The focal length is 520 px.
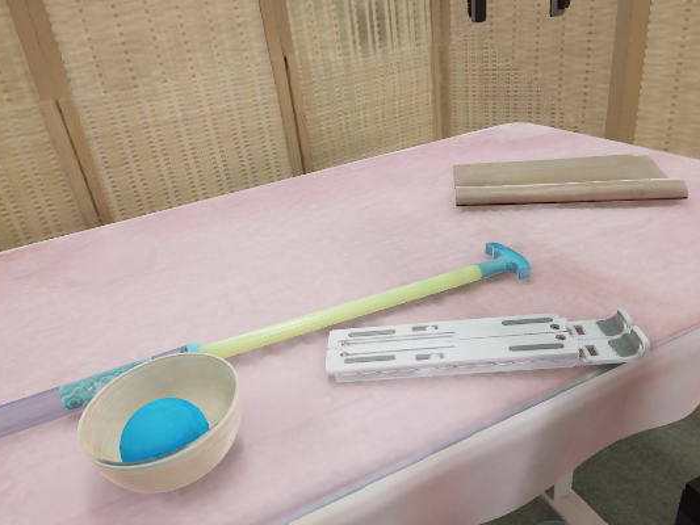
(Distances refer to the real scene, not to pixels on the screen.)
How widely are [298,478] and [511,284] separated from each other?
0.321 metres

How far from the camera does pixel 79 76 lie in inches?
41.14

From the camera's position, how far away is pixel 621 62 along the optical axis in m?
1.181

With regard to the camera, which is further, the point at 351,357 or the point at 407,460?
the point at 351,357

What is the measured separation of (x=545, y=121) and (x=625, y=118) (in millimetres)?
194

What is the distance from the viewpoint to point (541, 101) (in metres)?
1.343

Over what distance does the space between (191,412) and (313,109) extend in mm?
1039

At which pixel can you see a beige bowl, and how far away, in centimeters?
[222, 404], 42.5 centimeters

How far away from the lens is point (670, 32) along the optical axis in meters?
1.094

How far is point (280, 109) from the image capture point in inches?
48.67

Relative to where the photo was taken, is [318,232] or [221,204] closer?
[318,232]

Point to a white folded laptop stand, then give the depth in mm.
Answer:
(508, 352), 446 mm

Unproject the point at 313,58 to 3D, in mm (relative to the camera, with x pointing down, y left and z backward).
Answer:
(-489, 88, -1243)

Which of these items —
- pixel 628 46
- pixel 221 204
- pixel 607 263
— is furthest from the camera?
pixel 628 46

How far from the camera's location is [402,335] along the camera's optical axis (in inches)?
19.15

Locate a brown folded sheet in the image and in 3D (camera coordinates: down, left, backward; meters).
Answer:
(499,188), at (-0.108, -0.218, -0.760)

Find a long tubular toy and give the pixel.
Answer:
(20, 416)

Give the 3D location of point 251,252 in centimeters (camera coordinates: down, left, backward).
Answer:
(-1.4, 13.9, -73.0)

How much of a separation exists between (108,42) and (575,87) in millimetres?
1062

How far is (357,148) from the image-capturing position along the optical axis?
4.643 ft

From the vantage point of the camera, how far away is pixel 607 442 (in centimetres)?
52.8
